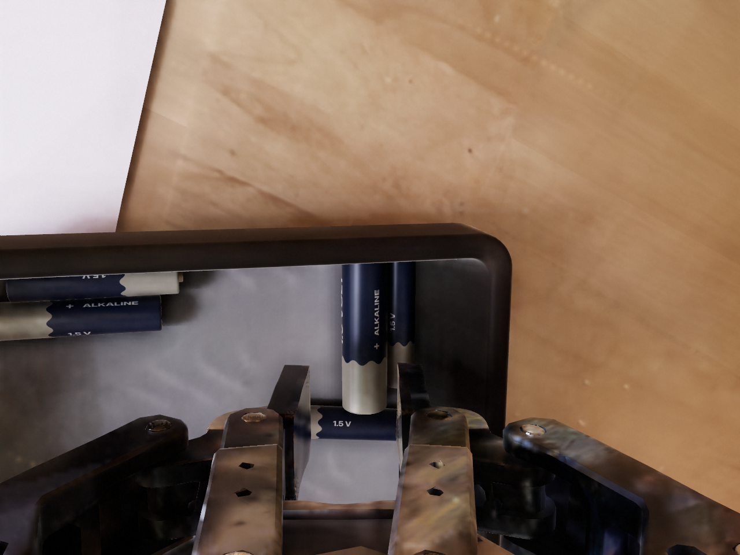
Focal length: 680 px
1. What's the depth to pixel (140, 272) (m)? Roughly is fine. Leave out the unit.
0.15
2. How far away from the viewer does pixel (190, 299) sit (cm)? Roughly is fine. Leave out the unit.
20
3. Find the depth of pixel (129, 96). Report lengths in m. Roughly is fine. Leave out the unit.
0.19
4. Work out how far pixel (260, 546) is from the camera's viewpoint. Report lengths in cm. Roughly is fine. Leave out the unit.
9
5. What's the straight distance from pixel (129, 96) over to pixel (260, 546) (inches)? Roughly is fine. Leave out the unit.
5
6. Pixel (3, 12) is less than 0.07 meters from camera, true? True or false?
false
